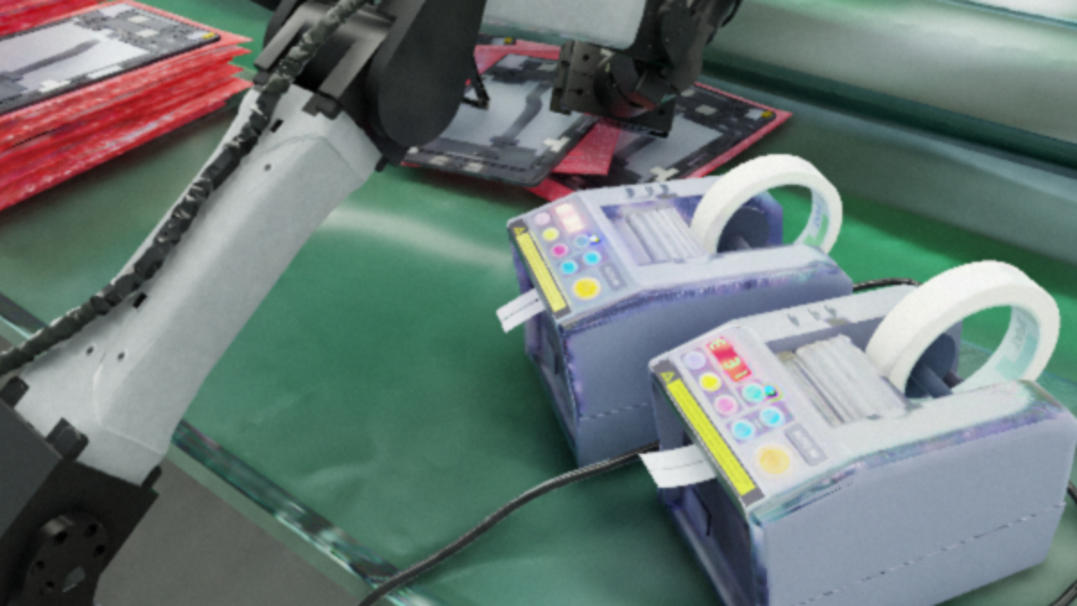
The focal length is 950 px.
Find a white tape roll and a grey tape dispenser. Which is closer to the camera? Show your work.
White tape roll: pixel (1024, 341), depth ≈ 51.1 cm
Grey tape dispenser: pixel (844, 544), depth ≈ 44.3 cm
Comparison: 44.3 < 51.1
Answer: grey tape dispenser
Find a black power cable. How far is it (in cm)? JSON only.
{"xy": [391, 587], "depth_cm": 51.9}
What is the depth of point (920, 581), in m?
0.486
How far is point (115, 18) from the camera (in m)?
1.004
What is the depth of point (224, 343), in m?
0.462
